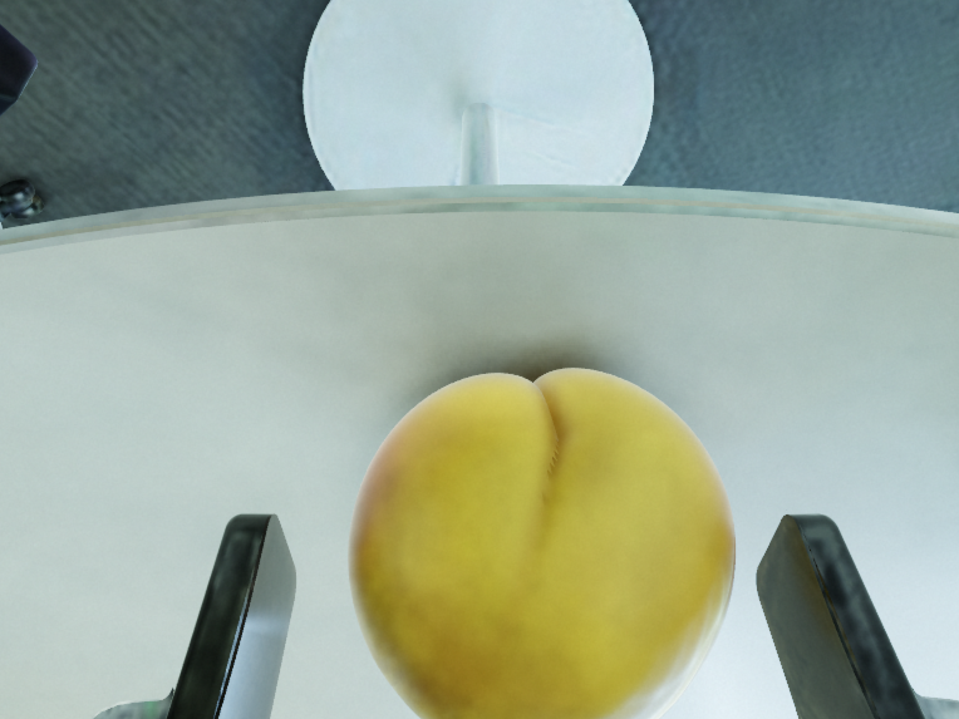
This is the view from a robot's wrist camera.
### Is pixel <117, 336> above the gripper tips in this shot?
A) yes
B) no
A

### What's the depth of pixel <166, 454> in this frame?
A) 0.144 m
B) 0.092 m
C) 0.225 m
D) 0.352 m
A

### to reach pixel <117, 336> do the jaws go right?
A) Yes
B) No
B

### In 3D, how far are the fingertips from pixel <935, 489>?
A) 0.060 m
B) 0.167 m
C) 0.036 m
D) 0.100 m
D

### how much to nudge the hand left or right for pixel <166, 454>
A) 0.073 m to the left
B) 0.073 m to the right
A

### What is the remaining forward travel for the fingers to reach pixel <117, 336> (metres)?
0.017 m

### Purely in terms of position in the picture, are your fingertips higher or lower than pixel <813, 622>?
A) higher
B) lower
A

